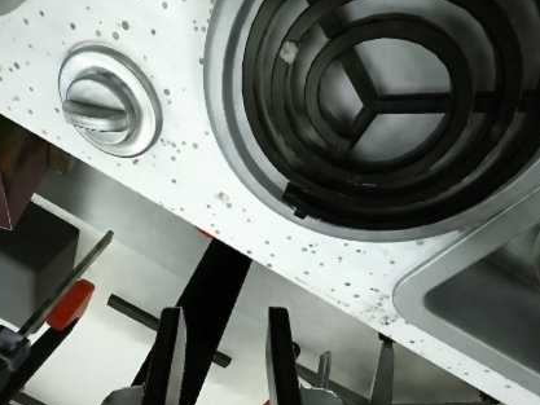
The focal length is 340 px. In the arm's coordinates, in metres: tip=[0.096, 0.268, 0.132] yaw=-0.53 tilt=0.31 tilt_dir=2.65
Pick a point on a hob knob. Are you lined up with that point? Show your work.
Hob knob: pixel (95, 111)
Where the gripper would land: (272, 205)
Offset right in the image ≈ -0.081 m
Offset up in the image ≈ 0.047 m
Image right, in the arm's axes = (cos(yaw), sin(yaw)) = (cos(-0.53), sin(-0.53)) = (0.863, -0.506)
Image up, in the arm's axes = (-sin(yaw), cos(yaw)) = (0.506, 0.863)
Move = offset right × image right + offset up × image up = -0.081 × (0.863, -0.506) + 0.047 × (0.506, 0.863) = (-0.046, 0.082) m
Goal = tip + move = (0.096, 0.268) + (-0.046, 0.082) = (0.050, 0.350) m
Length of the move = √((-0.046)² + 0.082²) = 0.094 m
Lined up (within 0.02 m)? 0.094 ≥ 0.02, so no
